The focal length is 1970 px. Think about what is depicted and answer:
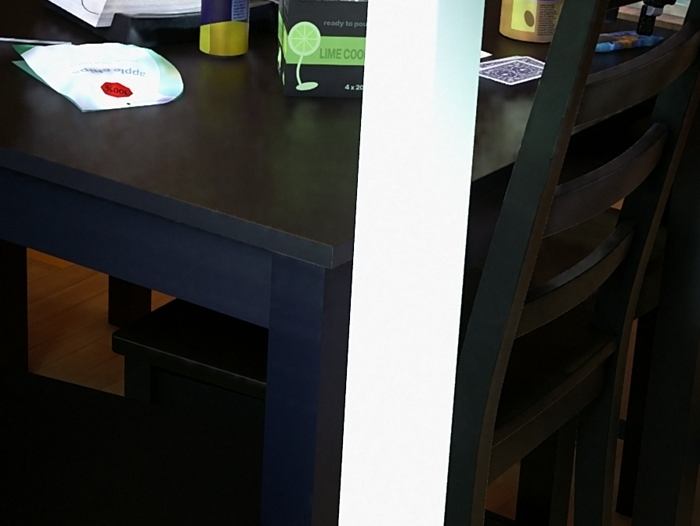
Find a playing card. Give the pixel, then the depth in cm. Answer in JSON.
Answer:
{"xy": [519, 75], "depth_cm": 227.2}

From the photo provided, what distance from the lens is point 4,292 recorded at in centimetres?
307.9

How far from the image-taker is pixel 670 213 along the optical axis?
2.56 m

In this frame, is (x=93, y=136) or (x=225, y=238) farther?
(x=93, y=136)

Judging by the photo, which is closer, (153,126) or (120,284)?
(153,126)

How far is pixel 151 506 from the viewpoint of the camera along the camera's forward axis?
1.93m

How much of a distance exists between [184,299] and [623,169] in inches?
20.16

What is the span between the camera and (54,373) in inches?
126.27

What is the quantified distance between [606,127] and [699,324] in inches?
19.55

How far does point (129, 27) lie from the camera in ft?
7.61

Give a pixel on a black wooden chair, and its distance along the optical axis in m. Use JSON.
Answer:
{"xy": [519, 382], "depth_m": 2.215}

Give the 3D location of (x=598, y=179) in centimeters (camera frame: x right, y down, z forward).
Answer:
(26.0, -8.8, 205.6)

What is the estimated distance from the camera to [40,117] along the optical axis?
6.784 feet

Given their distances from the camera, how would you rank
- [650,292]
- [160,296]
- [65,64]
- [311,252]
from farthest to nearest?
[160,296] > [650,292] > [65,64] > [311,252]

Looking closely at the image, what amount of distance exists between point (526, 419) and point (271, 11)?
0.62 meters

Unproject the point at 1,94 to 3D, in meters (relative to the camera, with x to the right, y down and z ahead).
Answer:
(-0.377, -0.182, 2.134)

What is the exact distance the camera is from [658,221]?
2.31 m

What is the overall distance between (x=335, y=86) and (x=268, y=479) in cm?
50.5

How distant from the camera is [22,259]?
10.148ft
